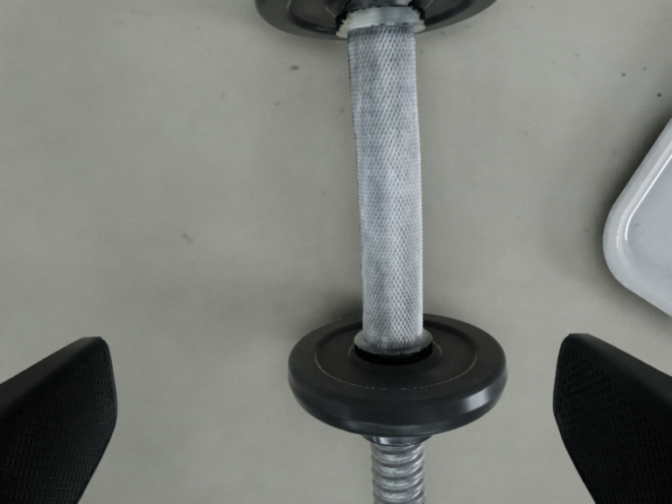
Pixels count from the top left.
(1) the black plate at (433, 406) relative to the jaws, all three axes please
Answer in a sentence.
Solution: Along the gripper's own axes, the black plate at (433, 406) is offset from the fingertips by 3.5 cm to the right, 5.0 cm down and 5.6 cm forward.
(2) How much lateral travel brings the tool tip in line with the silver dumbbell bar at (378, 133)? Answer in a sentence.
Solution: Measured sideways from the fingers, the position of the silver dumbbell bar at (378, 133) is 1.7 cm to the right.
(3) hmm, the spot at pixel (136, 155)... left of my hand or right? Answer in a sentence.
Solution: To reach the spot at pixel (136, 155), the hand has to go left.
(4) Looking down the gripper's axis, how far ahead of the tips is the silver dumbbell bar at (378, 133)? Answer in a sentence.
Solution: In the gripper's forward direction, the gap from the tips to the silver dumbbell bar at (378, 133) measures 10.1 cm.
